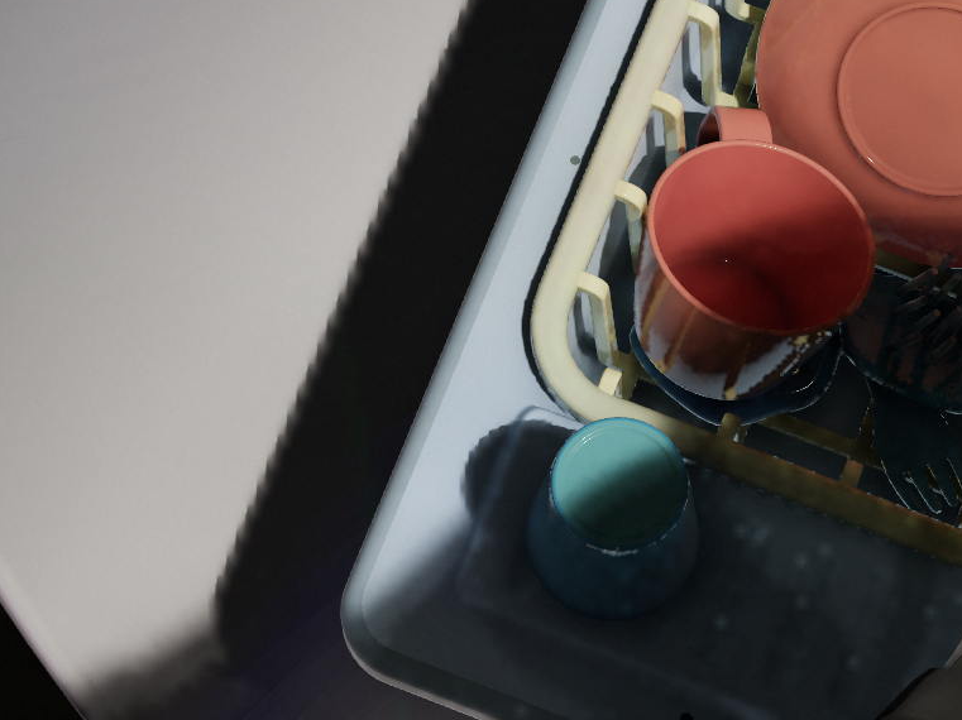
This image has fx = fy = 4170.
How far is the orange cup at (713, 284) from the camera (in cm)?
103.4
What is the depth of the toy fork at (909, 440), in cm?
105.6
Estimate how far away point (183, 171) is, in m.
1.119
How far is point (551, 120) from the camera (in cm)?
102.2
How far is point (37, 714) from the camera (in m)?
2.128
